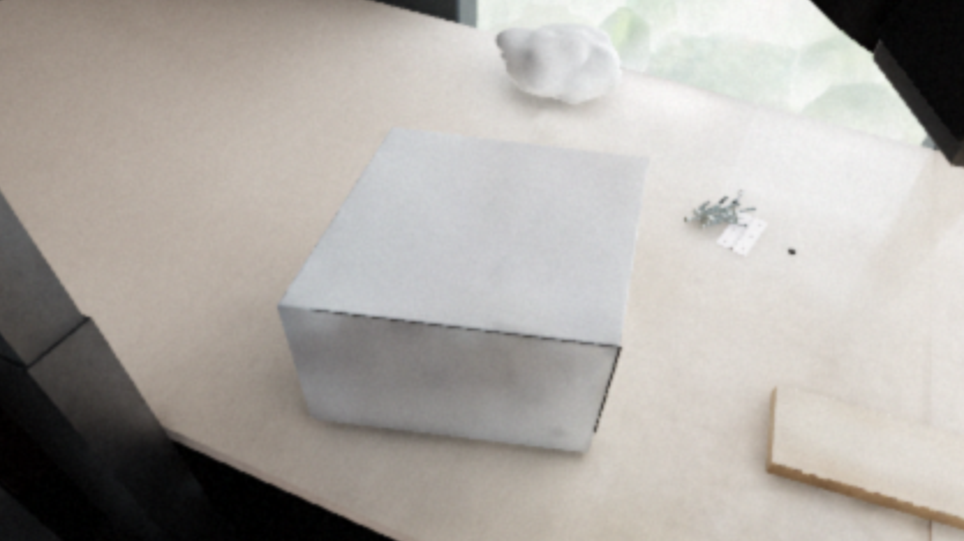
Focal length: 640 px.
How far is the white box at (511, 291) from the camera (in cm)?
43.1
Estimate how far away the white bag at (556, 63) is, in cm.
84.0
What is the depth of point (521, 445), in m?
0.507
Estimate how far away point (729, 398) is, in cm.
55.4
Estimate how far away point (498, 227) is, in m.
0.473
